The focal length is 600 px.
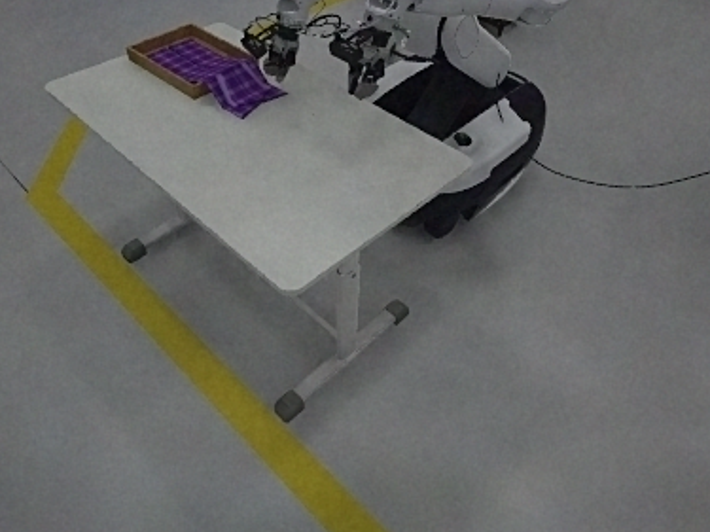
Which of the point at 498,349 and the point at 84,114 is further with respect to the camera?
the point at 498,349

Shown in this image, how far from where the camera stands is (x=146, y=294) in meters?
1.908

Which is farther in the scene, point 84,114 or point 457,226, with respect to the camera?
point 457,226

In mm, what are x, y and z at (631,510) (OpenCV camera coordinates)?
(672, 588, 1542)

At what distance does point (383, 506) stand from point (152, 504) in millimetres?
563

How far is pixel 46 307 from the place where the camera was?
1.865 meters

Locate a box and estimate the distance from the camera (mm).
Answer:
(173,38), 1714 mm

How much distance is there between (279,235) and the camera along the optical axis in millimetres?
1203

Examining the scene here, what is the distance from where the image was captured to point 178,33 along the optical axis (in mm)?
1718

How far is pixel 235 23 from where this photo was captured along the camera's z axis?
9.981 ft

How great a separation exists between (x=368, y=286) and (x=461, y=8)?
98.8 cm

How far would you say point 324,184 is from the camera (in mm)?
1319

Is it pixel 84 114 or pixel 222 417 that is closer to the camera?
pixel 84 114

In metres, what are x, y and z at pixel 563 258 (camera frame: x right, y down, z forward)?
(0.705, -0.032, 2.055)

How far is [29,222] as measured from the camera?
2092 millimetres

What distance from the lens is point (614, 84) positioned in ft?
9.029

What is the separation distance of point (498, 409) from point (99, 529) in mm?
1051

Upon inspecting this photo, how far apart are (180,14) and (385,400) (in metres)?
2.447
